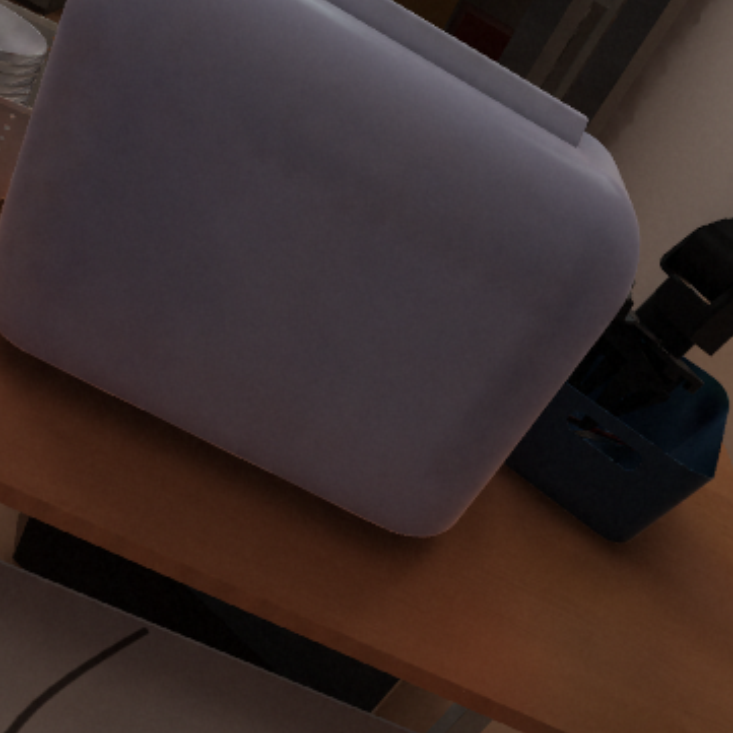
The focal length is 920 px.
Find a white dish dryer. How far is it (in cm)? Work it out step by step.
Location: (191, 86)
Endpoints: (40, 86), (582, 357)
Apparent span = √((582 - 40)² + (357 - 86)²) = 606 px
Actual span ≈ 34.3 cm
Depth = focal length × actual span / apparent span = 920 × 34.3 / 606 = 52.1 cm
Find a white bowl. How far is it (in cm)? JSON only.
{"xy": [9, 45], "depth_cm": 74.5}
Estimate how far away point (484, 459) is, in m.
0.60
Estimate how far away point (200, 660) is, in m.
0.62
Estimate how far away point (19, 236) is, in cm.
55.3
